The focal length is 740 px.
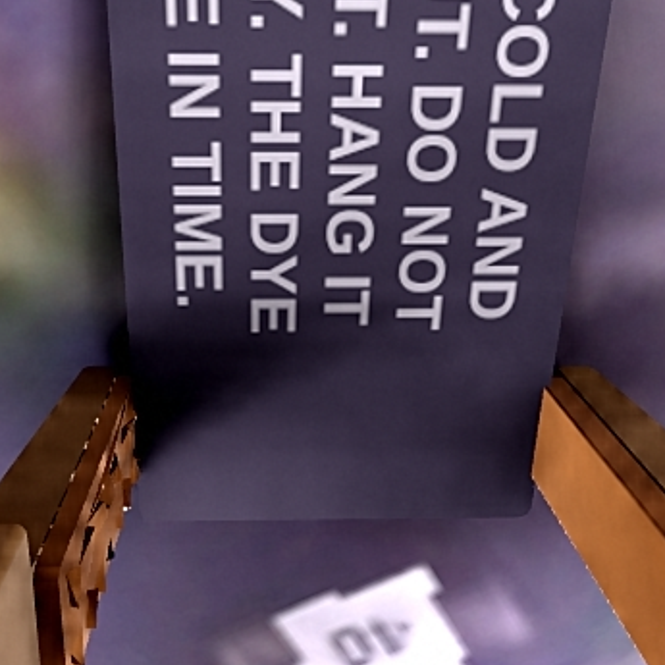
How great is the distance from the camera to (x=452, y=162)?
0.076 m

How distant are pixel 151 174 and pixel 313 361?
0.027 meters

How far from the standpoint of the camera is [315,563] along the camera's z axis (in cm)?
10.5

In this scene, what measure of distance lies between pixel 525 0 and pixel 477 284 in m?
0.029

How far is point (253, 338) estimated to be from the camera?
0.268ft

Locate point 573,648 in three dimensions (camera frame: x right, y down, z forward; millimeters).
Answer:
(35, 46, 115)

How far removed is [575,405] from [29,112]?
0.069 m

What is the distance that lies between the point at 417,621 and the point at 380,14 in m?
0.083

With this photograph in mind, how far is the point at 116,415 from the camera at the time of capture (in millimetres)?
77

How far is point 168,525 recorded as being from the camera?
0.101 metres

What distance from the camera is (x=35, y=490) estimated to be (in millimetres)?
64

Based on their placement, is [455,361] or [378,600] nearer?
[455,361]

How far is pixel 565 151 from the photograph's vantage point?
0.251 ft

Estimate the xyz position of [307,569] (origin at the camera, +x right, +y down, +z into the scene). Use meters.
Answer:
(-0.004, 0.033, 0.106)

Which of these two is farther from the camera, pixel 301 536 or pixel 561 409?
pixel 301 536

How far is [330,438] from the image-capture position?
8.8cm

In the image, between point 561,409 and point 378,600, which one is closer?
point 561,409

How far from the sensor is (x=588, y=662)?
0.116 meters

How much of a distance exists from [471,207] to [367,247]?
0.038ft

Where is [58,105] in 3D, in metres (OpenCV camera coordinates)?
(-0.031, -0.025, 0.078)
